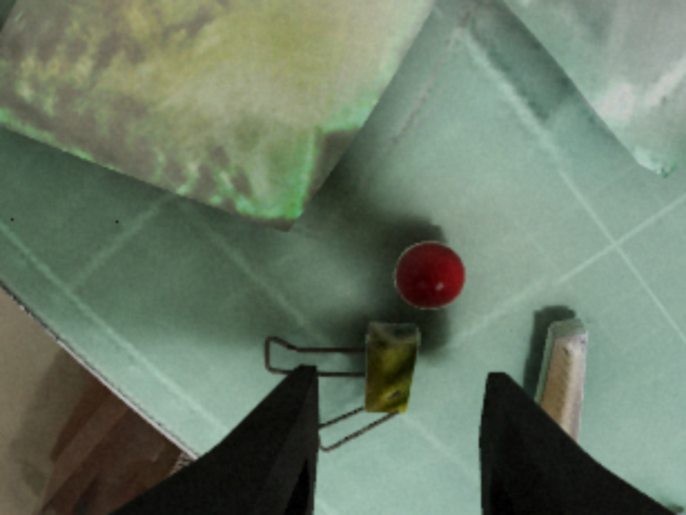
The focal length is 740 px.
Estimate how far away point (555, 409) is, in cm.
12.2
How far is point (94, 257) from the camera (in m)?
0.115
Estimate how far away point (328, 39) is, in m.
0.090
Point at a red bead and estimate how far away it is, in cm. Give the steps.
Location: (415, 277)
Edges: (394, 275), (465, 275)
Size in the image = 465 - 394 = 71 px
Real size ≈ 1.0 cm
Distance from the camera = focal length × real size / size in the image = 740 × 1.0 / 71 = 10.4 cm
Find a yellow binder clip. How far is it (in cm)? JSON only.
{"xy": [388, 353], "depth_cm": 11.5}
